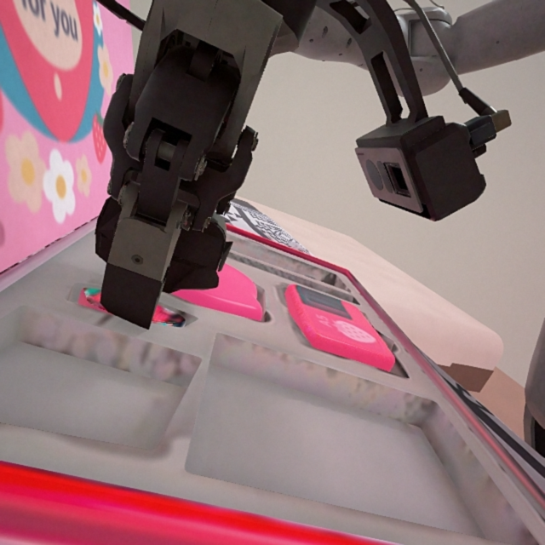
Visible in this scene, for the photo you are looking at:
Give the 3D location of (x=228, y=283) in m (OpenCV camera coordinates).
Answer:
(-0.028, 0.007, 0.241)

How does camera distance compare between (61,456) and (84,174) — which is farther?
(84,174)

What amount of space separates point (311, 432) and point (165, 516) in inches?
3.68

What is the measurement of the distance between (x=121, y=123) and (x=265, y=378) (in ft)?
0.431

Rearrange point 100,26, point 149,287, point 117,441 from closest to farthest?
point 117,441, point 149,287, point 100,26

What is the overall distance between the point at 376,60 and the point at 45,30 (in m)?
0.153

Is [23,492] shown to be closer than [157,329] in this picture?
Yes

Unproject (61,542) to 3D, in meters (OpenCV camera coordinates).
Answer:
(-0.048, 0.062, 0.087)

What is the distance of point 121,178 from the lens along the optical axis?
5.17 inches

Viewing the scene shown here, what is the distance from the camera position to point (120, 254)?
0.452ft

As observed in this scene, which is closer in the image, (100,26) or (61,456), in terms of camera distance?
(61,456)

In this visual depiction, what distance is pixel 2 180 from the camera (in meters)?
0.144

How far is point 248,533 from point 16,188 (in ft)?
0.494

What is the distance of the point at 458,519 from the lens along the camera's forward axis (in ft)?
0.509

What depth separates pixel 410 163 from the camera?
149 mm

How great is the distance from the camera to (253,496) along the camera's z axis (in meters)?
0.104

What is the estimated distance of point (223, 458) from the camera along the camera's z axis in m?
0.136

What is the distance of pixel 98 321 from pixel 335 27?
53.7 cm

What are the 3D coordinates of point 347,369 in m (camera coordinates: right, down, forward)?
(0.039, 0.051, 0.200)

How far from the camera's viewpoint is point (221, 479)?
0.127 metres

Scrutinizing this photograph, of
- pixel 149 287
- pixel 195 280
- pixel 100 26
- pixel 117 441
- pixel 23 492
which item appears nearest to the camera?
pixel 23 492

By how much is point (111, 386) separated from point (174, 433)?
0.044 meters

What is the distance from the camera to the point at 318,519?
0.105m
